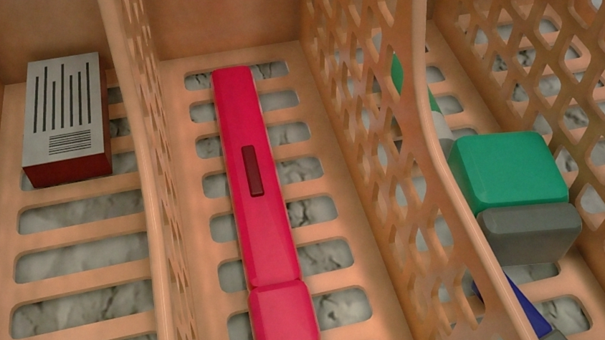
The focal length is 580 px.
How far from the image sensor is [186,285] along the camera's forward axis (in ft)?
0.704

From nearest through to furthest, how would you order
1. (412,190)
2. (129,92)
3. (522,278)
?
(129,92)
(412,190)
(522,278)

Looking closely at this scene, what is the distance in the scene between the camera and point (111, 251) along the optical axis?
24.7cm

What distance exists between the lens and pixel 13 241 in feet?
0.801

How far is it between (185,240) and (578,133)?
7.63 inches

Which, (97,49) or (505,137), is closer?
(505,137)

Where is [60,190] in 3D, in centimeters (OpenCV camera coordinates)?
(-10.9, 0.9, 26.1)

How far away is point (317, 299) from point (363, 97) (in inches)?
3.24

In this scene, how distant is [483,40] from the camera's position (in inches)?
13.27

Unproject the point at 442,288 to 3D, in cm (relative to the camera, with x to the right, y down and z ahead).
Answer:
(5.7, 4.8, 23.8)

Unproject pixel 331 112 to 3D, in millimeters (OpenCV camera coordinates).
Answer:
(14, -28, 281)

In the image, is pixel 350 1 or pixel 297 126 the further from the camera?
pixel 297 126

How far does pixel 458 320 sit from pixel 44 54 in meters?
0.240

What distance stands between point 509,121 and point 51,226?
215 millimetres

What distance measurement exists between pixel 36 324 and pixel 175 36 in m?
0.157

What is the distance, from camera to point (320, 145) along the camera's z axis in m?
0.279

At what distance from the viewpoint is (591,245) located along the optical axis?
0.234 meters

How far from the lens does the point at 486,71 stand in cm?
29.0

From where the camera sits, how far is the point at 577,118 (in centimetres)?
29.8

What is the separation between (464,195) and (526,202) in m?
0.023

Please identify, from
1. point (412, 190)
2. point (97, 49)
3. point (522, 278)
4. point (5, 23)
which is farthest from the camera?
point (97, 49)

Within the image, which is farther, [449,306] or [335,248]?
[335,248]

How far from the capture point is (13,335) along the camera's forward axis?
224 millimetres
